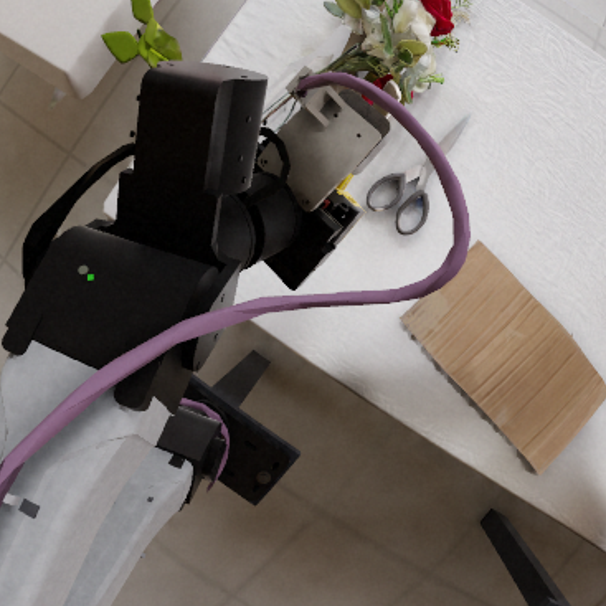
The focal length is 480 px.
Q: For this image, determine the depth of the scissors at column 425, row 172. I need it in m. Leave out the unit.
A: 0.49
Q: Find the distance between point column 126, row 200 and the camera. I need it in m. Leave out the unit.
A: 0.21
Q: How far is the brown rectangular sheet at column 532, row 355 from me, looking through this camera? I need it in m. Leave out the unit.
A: 0.49
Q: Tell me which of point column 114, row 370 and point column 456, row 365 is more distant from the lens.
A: point column 456, row 365
